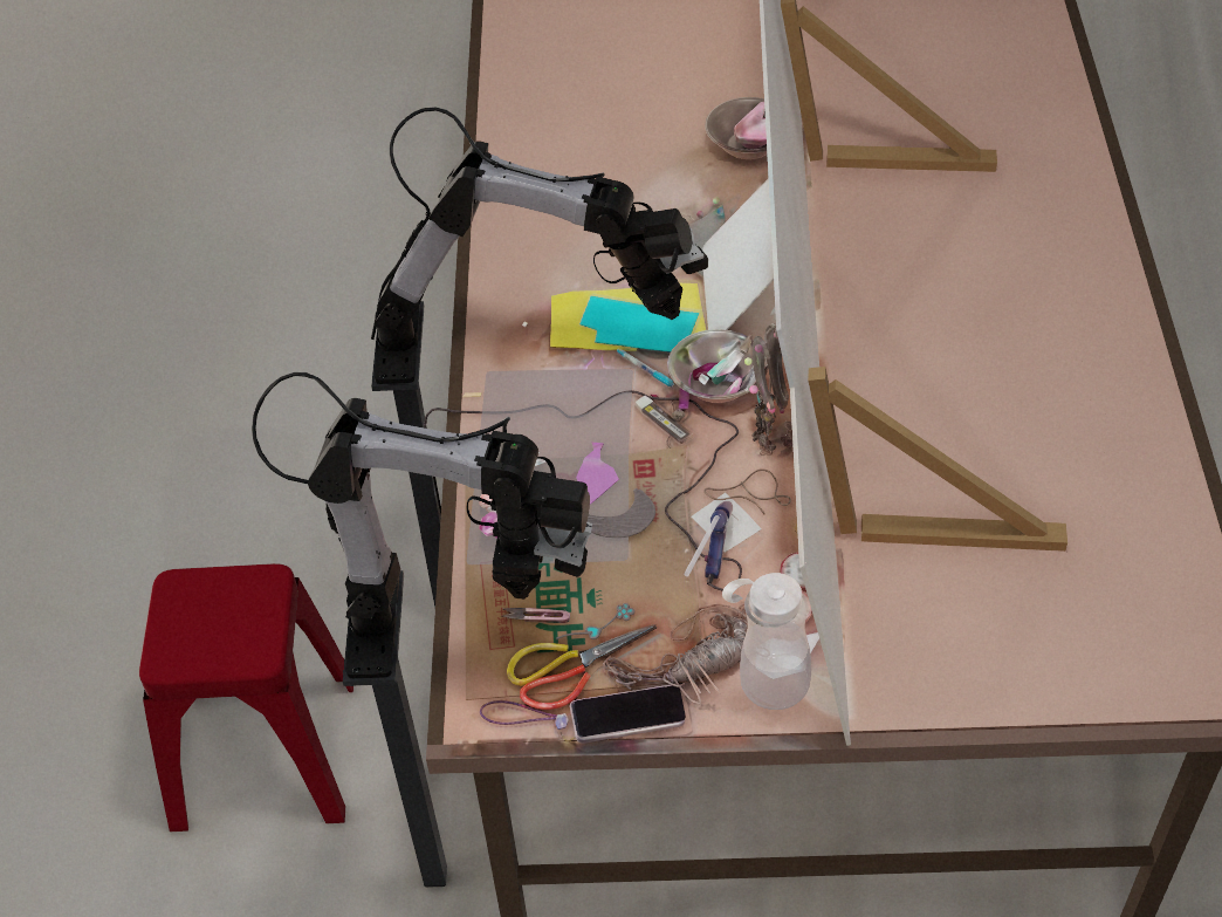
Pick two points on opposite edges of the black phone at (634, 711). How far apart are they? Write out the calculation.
Actual size ≈ 16.7 cm
Edge pixels: (572, 722), (683, 703)
Size in pixels = sqrt((683 - 572)^2 + (722 - 703)^2) = 113 px
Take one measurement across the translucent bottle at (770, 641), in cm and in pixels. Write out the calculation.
Actual size ≈ 9.7 cm
Edge pixels: (742, 648), (806, 634)
Size in pixels = sqrt((806 - 742)^2 + (648 - 634)^2) = 66 px
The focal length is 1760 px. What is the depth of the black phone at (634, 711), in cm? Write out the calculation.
Distance = focal length * actual size / size in pixels = 1760 * 16.7 / 113 = 260.1 cm
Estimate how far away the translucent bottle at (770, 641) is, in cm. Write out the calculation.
Distance = focal length * actual size / size in pixels = 1760 * 9.7 / 66 = 258.7 cm
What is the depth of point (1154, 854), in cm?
297.1
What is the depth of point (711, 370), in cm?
299.4
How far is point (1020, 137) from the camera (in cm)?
340.3
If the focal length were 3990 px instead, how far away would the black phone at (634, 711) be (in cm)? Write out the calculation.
Distance = focal length * actual size / size in pixels = 3990 * 16.7 / 113 = 589.7 cm
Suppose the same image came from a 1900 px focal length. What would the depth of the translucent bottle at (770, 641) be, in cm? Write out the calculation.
Distance = focal length * actual size / size in pixels = 1900 * 9.7 / 66 = 279.2 cm
